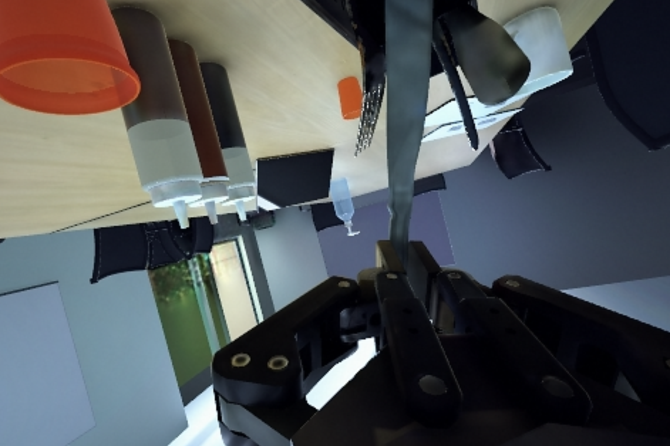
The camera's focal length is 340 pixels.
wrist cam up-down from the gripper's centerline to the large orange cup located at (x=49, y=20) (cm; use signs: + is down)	-11.4
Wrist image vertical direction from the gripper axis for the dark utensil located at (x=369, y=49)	up
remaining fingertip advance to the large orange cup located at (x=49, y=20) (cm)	4.3
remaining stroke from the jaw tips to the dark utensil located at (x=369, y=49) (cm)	5.2
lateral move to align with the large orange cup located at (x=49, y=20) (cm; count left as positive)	+18.2
